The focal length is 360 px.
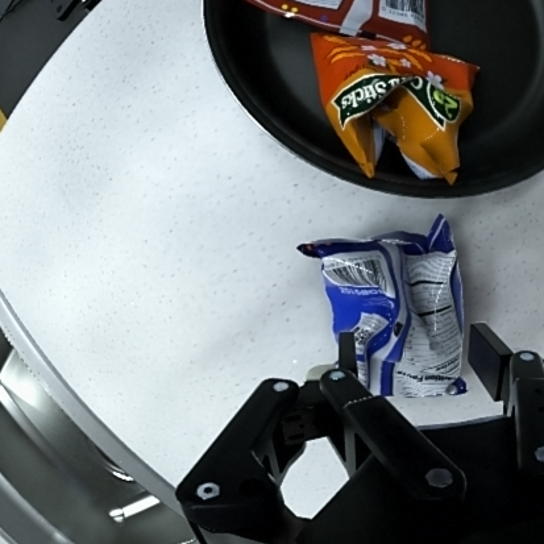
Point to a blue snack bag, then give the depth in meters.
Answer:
(406, 304), 0.207 meters

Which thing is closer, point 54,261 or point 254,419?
point 254,419

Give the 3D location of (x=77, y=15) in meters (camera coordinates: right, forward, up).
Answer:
(-0.269, 0.331, 0.301)

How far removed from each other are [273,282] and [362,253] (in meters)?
0.085

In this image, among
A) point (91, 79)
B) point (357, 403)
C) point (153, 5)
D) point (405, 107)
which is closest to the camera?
point (357, 403)

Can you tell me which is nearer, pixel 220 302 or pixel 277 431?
pixel 277 431

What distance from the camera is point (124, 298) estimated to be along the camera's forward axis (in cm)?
30.4

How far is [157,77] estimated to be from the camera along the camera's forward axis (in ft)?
0.820

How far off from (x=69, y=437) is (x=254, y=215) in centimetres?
59.9

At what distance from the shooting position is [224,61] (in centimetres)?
18.3

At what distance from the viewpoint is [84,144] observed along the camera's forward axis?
0.275 m

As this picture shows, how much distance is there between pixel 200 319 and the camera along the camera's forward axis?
0.294 m

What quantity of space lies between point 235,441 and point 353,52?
0.649 ft

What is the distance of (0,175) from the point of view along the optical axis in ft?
0.994

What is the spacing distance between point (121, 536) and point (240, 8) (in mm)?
824

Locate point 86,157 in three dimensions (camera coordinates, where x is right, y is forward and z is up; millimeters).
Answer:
(-167, 278, 92)

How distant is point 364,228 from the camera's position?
9.91 inches

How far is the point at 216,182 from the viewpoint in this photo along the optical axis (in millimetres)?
263

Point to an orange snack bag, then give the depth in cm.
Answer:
(430, 90), 15.1 cm
